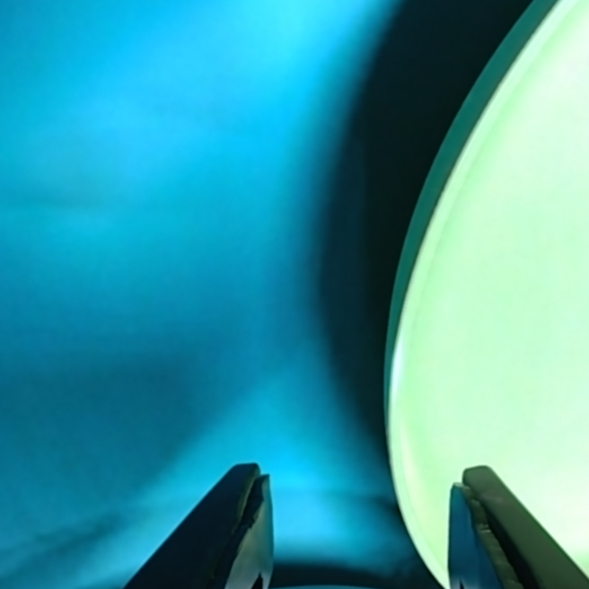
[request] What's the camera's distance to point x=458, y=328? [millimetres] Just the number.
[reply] 147
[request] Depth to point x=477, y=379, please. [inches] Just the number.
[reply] 6
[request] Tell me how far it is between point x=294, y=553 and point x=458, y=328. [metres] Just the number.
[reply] 0.06
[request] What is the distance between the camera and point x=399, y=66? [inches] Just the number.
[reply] 5
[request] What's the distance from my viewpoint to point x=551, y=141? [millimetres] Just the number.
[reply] 134
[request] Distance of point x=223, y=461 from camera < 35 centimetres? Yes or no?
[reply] yes
